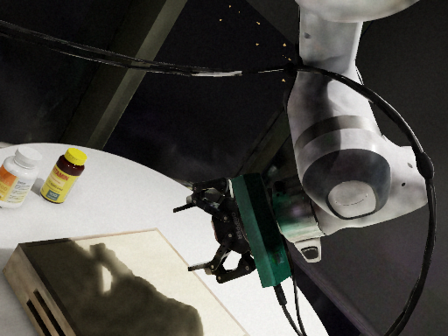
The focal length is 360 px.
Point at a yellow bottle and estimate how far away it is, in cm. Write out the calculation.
Pixel: (68, 175)
Edge pixels: (49, 201), (72, 162)
Apparent size = sqrt((72 - 49)**2 + (201 - 162)**2) = 45 px
True size ~ 9.1 cm
Depth = focal length * true size / apparent size = 360 * 9.1 / 45 = 72.8 cm
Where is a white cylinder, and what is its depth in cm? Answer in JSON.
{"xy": [24, 152], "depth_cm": 60.5}
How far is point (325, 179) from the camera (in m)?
0.359
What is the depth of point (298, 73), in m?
0.422
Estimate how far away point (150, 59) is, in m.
1.126
